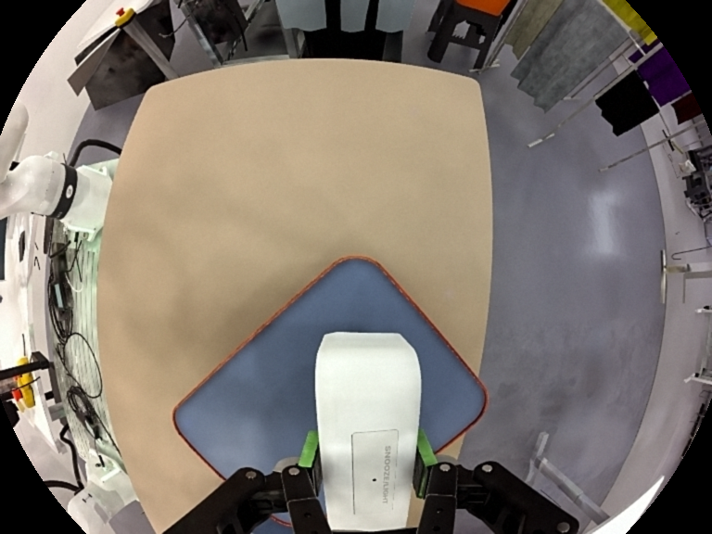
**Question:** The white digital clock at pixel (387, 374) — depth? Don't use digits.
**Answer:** eleven centimetres

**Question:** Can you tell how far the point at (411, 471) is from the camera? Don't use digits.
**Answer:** ten centimetres

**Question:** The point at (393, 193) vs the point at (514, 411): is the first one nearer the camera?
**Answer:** yes

